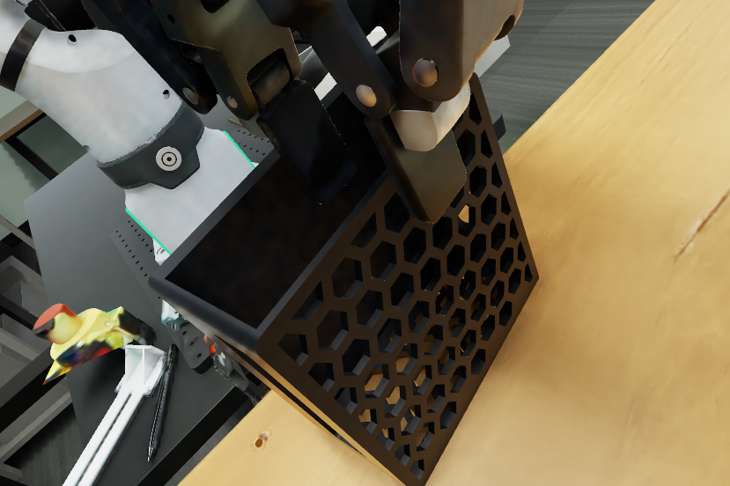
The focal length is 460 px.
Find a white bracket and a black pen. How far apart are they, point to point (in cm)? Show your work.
White bracket: at (103, 440), depth ~ 47.3 cm
Black pen: at (156, 417), depth ~ 45.3 cm
Gap across the image ~ 7.0 cm
Depth gap = 47.3 - 45.3 = 2.0 cm
Straight-line distance = sqrt(gap across the image**2 + depth gap**2) = sqrt(7.0**2 + 2.0**2) = 7.3 cm
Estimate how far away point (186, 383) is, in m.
0.481
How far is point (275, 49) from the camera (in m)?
0.137
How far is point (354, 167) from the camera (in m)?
0.171
